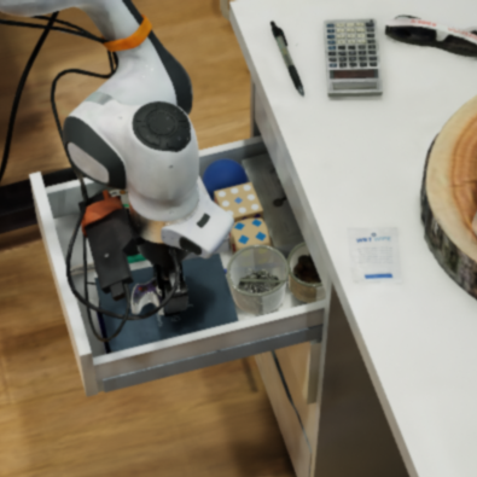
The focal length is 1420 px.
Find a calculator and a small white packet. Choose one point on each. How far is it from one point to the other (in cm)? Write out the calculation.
Calculator: pixel (360, 47), depth: about 186.8 cm
Small white packet: pixel (367, 260), depth: about 168.9 cm
Offset in the image plane: about 29.1 cm
Depth offset = 186.8 - 168.9 = 17.9 cm
Straight-line distance = sqrt(offset in the image plane^2 + depth offset^2) = sqrt(29.1^2 + 17.9^2) = 34.2 cm
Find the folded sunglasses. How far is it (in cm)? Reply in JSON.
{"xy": [396, 27], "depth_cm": 189.2}
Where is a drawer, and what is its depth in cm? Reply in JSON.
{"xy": [273, 373], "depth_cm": 235.9}
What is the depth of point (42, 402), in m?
2.503
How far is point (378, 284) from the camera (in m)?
1.673
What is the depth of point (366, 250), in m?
1.697
